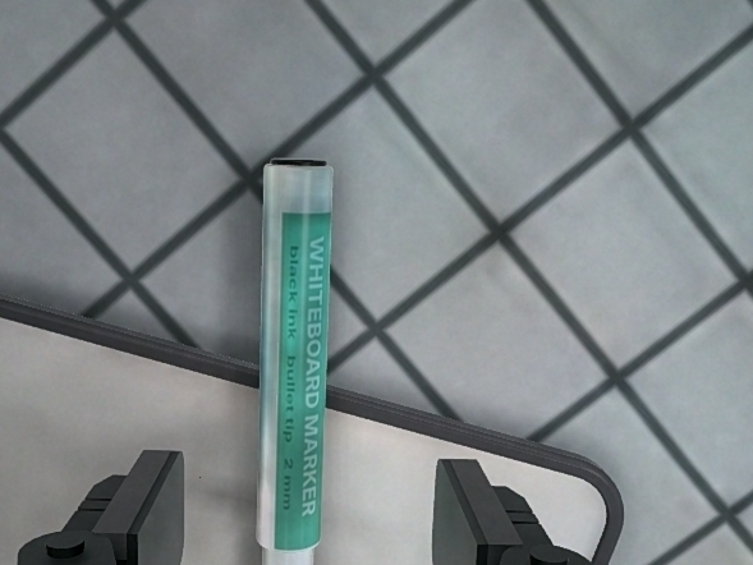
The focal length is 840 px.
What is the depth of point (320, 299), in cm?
18.4
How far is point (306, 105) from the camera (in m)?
0.195
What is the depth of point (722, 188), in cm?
19.8
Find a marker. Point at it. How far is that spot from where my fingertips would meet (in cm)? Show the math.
Where the fingertips would meet: pixel (308, 513), depth ~ 15.3 cm
Marker: pixel (299, 533), depth ~ 19.3 cm
Ahead = object depth - fingertip depth = 19.3 - 15.3 = 4.0 cm
Right of the fingertips ~ -0.2 cm
Down from the fingertips ~ 1.4 cm
Distance = sqrt(ahead**2 + right**2 + down**2) = sqrt(4.0**2 + (-0.2)**2 + 1.4**2) = 4.2 cm
